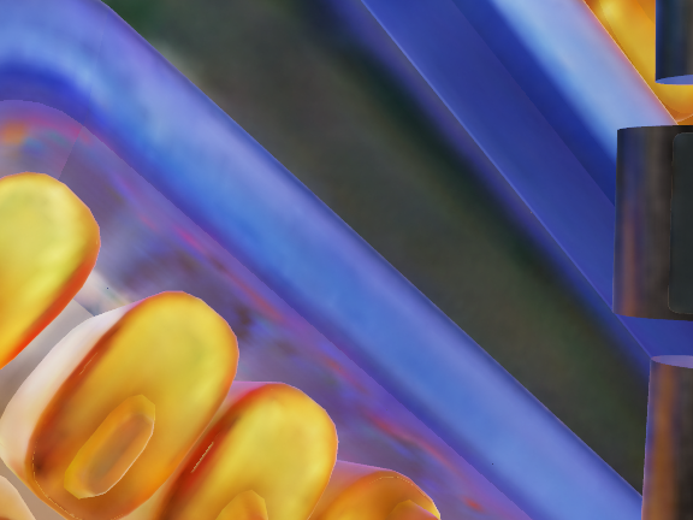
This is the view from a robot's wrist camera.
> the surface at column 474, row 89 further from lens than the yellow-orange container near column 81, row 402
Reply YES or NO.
YES.
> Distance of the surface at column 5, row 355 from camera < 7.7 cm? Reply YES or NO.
NO.
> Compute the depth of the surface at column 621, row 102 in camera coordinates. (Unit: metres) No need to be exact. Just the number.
0.20
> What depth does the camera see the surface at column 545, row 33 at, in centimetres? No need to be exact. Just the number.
20
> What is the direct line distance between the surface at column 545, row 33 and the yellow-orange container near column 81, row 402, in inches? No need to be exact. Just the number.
4
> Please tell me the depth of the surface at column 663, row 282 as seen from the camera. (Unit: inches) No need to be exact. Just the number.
5
